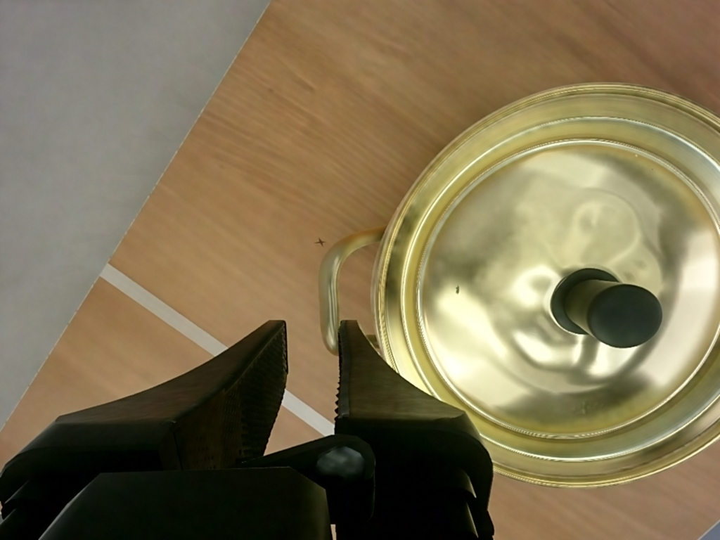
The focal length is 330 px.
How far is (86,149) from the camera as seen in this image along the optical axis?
15.7 cm

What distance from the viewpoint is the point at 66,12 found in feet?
0.38

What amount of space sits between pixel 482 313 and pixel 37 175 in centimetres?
20.4

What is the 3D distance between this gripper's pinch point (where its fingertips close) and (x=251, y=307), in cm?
11.9

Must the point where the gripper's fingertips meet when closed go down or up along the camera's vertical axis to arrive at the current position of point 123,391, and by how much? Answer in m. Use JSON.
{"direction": "down", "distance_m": 0.062}

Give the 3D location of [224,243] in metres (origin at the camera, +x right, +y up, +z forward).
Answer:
(-0.091, 0.018, 0.219)

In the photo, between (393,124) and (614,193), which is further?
(393,124)

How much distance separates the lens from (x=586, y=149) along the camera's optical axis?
0.13 meters

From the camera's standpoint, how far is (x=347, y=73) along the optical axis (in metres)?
0.20

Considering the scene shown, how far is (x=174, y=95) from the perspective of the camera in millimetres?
181

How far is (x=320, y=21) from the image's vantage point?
0.20 m

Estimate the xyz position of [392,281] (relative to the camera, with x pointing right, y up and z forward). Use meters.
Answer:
(0.014, -0.005, 0.138)

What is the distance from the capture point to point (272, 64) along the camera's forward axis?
0.20 meters

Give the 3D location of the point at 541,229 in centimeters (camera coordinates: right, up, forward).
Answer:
(7.3, 1.6, 13.1)

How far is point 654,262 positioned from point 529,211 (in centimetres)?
5.3

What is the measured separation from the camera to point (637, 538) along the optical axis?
0.23m

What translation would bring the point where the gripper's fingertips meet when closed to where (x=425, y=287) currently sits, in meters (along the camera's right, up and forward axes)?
(0.045, 0.019, 0.025)

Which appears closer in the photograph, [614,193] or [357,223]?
[614,193]

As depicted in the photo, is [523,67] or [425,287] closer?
[425,287]

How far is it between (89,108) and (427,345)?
0.18 metres

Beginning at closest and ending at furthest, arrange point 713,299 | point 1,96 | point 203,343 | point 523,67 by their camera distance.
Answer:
point 1,96 < point 713,299 < point 523,67 < point 203,343

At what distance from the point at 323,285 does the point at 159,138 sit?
0.15 meters

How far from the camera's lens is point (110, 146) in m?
0.17

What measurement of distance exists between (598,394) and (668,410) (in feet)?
0.12

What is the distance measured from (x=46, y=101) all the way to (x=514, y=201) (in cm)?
19.0

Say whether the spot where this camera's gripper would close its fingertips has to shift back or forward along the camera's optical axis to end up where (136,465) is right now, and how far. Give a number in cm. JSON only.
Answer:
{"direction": "back", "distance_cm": 7.5}

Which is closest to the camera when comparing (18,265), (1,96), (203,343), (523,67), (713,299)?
(1,96)
